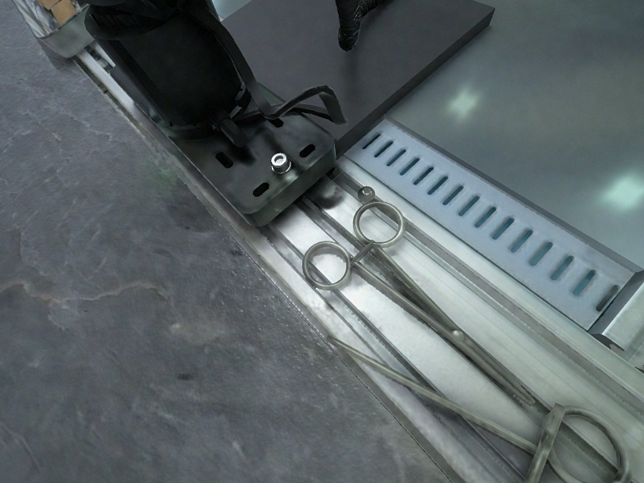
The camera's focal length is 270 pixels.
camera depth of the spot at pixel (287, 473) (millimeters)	123
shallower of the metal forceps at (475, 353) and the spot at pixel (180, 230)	metal forceps at (475, 353)
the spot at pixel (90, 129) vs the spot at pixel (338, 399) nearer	spot at pixel (338, 399)
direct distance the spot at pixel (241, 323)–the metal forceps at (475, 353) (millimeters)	122
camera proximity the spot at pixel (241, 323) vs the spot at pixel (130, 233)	spot at pixel (241, 323)
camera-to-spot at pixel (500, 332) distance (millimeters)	135
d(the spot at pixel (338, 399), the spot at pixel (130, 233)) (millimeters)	178
